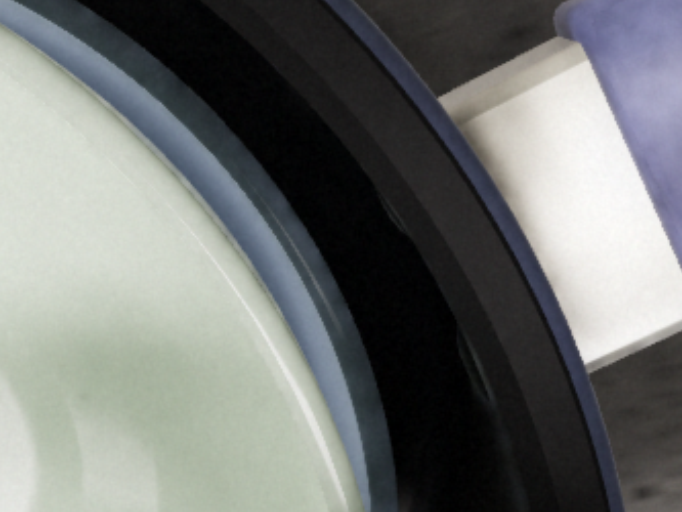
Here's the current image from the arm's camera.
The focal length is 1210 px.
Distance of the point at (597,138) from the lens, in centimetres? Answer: 10 centimetres.
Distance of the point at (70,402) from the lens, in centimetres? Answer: 15 centimetres.
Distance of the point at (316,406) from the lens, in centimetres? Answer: 9 centimetres.
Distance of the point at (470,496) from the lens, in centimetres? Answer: 17 centimetres.
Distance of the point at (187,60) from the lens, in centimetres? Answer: 17 centimetres.
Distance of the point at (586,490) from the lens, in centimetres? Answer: 9 centimetres.
